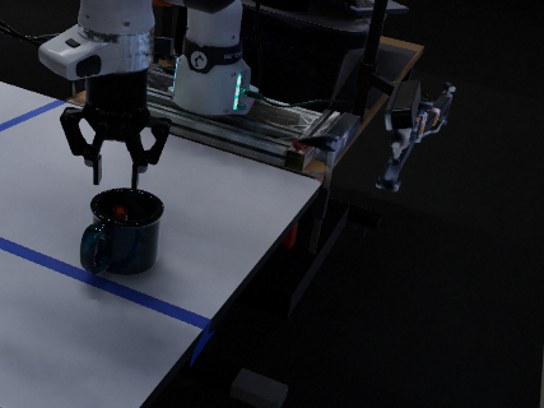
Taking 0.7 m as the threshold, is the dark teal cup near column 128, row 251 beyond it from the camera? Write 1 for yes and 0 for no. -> 1
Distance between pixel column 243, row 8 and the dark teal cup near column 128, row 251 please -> Looks like 0.79 m.
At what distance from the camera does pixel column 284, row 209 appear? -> I'd say 1.23 m.
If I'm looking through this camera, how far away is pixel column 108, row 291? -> 0.95 m.
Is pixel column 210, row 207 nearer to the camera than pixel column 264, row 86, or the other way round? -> The nearer one is pixel column 210, row 207.
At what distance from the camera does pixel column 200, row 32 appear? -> Maybe 1.35 m.
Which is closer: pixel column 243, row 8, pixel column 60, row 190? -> Looks like pixel column 60, row 190.
